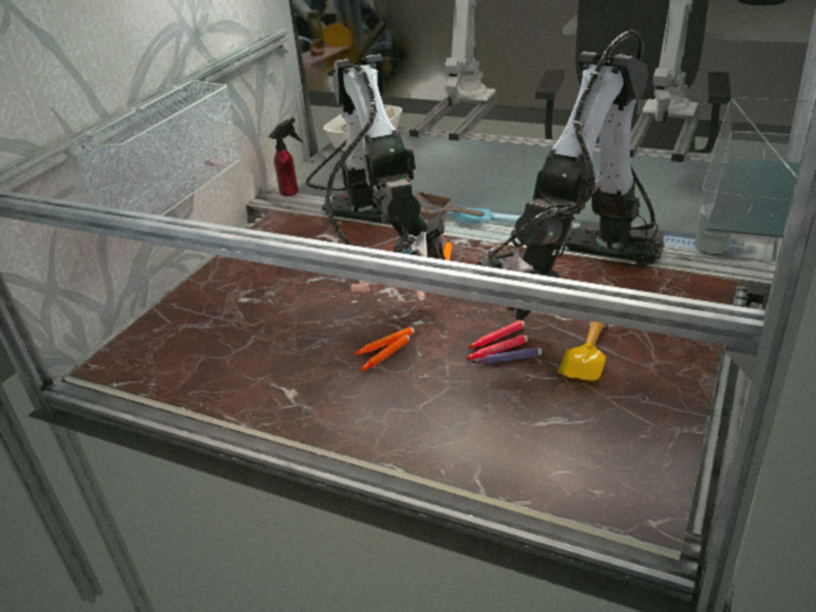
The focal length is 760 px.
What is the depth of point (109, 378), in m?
1.396
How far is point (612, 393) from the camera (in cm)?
125.3
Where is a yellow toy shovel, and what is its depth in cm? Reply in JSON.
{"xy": [587, 356], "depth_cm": 132.9}
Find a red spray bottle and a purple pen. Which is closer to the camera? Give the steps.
Red spray bottle: at (290, 181), depth ≈ 194.9 cm
Purple pen: at (515, 353), depth ≈ 133.8 cm
Compare the depths: 133.8 < 194.9
Closer: purple pen
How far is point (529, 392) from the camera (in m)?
1.272
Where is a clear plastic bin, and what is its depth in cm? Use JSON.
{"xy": [738, 214], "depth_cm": 100.6}
